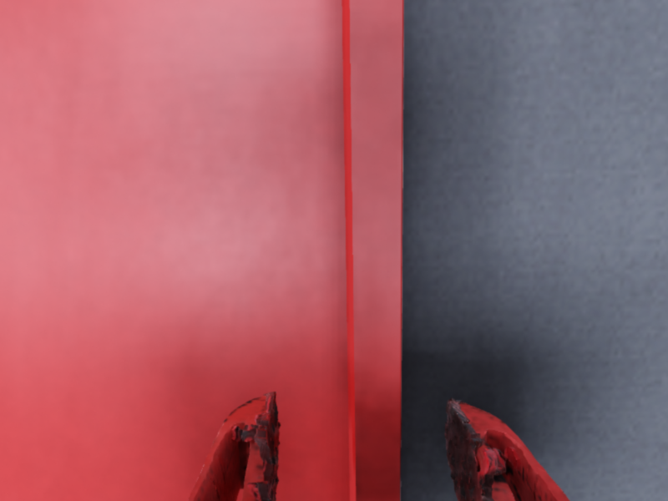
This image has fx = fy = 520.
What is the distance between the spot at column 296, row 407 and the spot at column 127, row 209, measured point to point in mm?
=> approx. 62 millimeters
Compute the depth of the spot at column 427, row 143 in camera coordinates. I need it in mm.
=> approx. 120 millimeters
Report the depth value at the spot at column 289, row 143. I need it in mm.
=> approx. 115 millimeters
